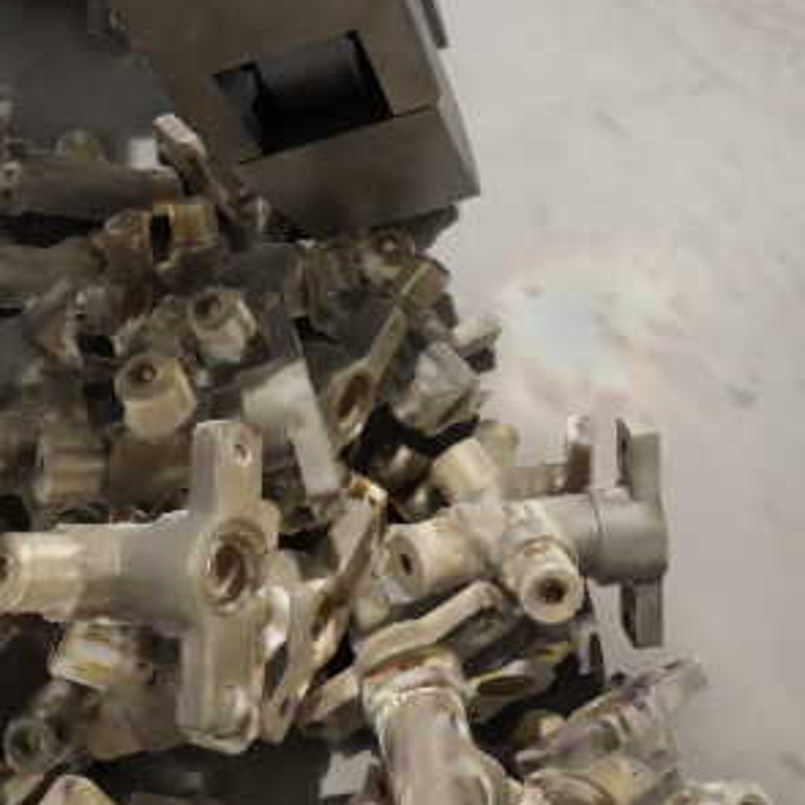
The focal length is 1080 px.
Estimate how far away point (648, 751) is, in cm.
16.4
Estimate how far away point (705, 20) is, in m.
0.292
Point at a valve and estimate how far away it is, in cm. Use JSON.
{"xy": [457, 549], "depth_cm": 16.2}
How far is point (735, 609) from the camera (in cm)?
20.9
